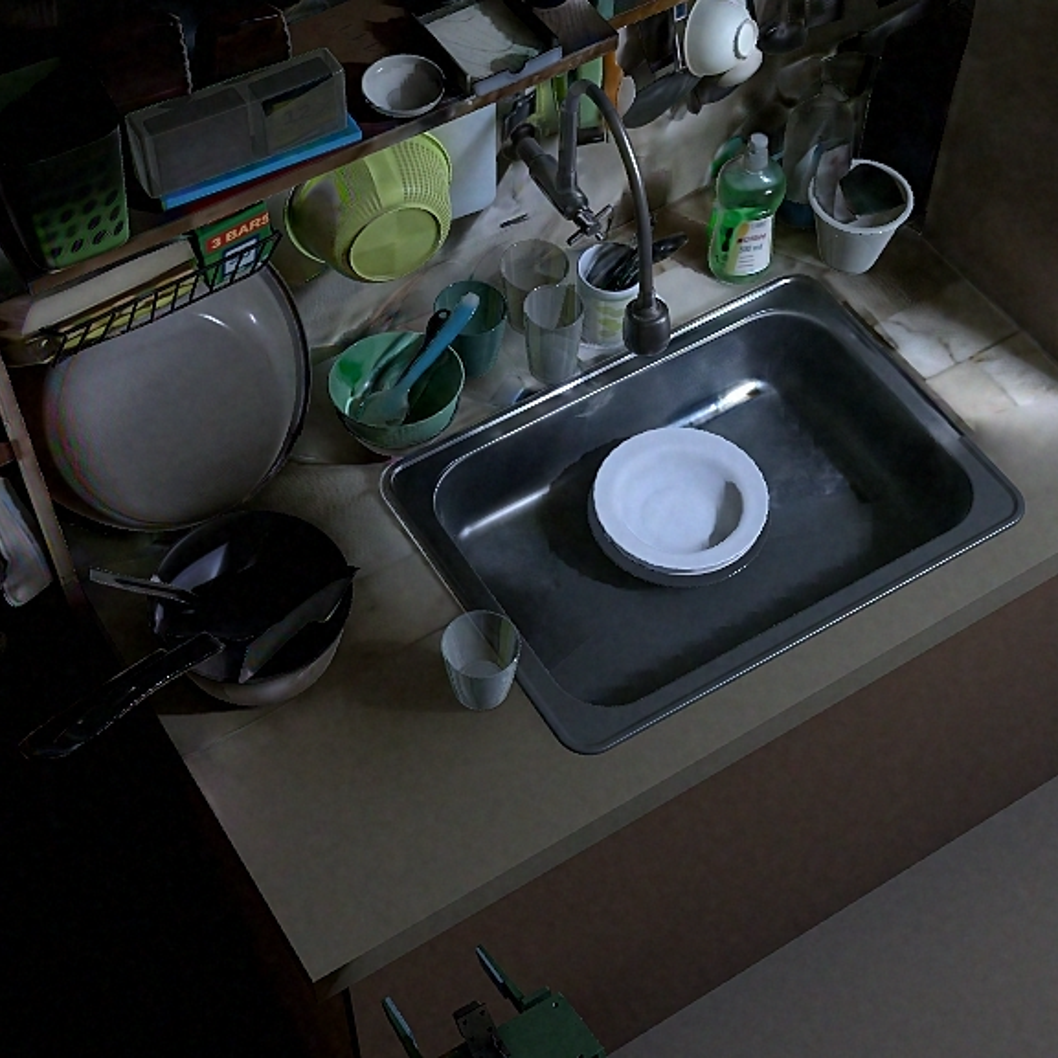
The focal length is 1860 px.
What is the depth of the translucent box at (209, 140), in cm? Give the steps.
True size ≈ 20.0 cm
Edges: (134, 166), (344, 94)
Size in the image = √((344 − 134)² + (166 − 94)²) = 222 px
Distance = focal length × true size / size in the image = 1860 × 20.0 / 222 = 167.6 cm
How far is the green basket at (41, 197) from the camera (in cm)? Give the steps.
True size ≈ 16.9 cm
Edges: (22, 66), (102, 254)
Size in the image = √((102 − 22)² + (254 − 66)²) = 204 px
Distance = focal length × true size / size in the image = 1860 × 16.9 / 204 = 154.1 cm
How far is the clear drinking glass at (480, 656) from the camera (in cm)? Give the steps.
True size ≈ 10.8 cm
Edges: (480, 609), (480, 710)
Size in the image = 710 − 609 = 101 px
Distance = focal length × true size / size in the image = 1860 × 10.8 / 101 = 198.9 cm
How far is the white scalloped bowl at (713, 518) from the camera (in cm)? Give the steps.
True size ≈ 20.4 cm
Edges: (593, 498), (767, 498)
Size in the image = 767 − 593 = 174 px
Distance = focal length × true size / size in the image = 1860 × 20.4 / 174 = 218.1 cm
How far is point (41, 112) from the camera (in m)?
1.60
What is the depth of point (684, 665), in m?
2.13
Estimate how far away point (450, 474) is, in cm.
215.8
